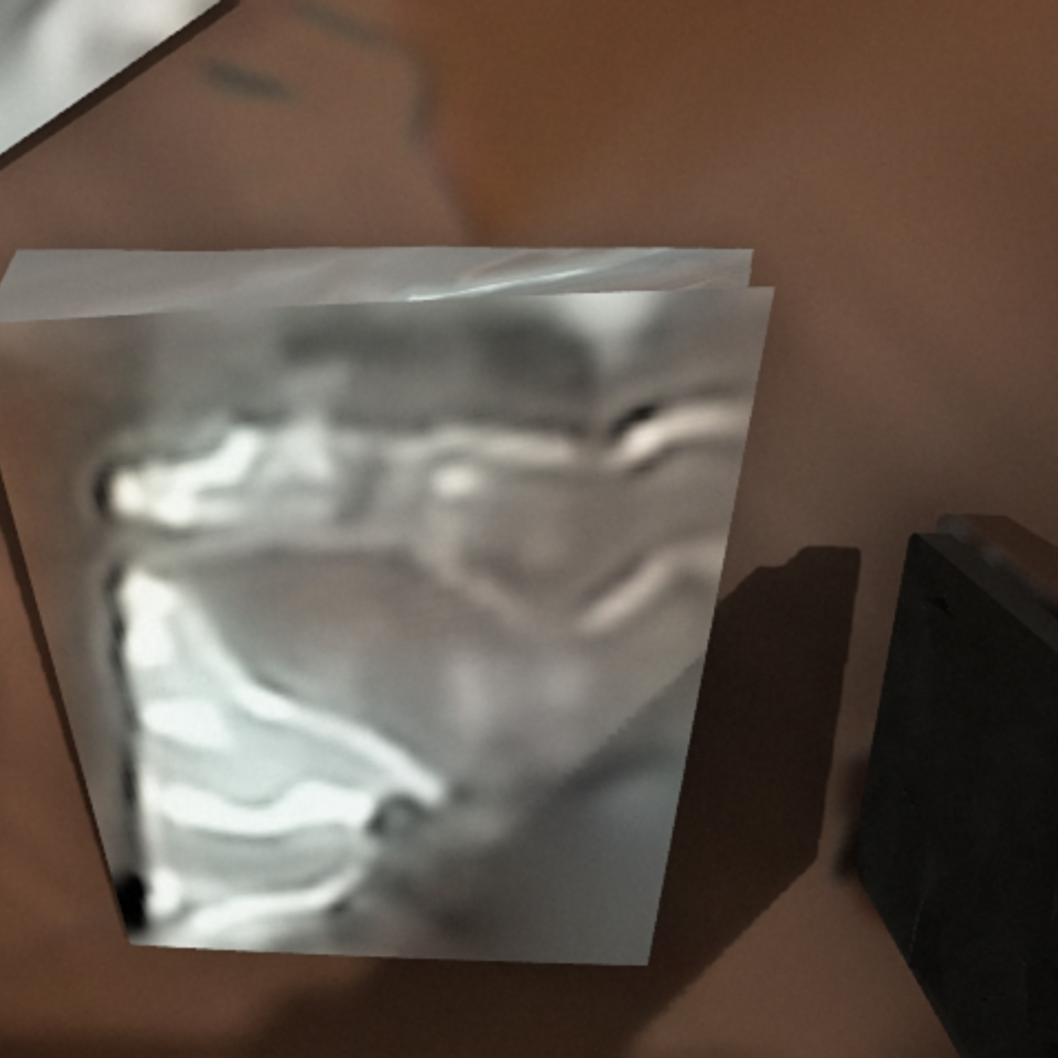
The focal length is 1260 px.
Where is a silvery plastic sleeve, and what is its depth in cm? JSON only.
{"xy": [448, 616], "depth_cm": 8.5}
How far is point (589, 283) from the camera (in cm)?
7.8
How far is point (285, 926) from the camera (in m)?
0.096
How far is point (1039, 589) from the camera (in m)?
0.064
